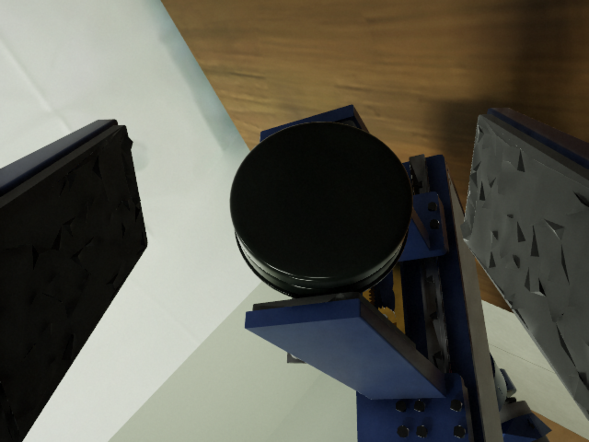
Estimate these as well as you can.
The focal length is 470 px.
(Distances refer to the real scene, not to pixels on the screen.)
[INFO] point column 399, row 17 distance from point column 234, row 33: 16.4 cm
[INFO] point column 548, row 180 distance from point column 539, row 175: 0.2 cm
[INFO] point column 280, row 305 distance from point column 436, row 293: 10.2 cm
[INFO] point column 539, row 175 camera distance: 6.2 cm
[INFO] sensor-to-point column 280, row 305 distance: 10.1 cm
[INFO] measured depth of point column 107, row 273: 7.6 cm
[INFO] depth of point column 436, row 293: 18.4 cm
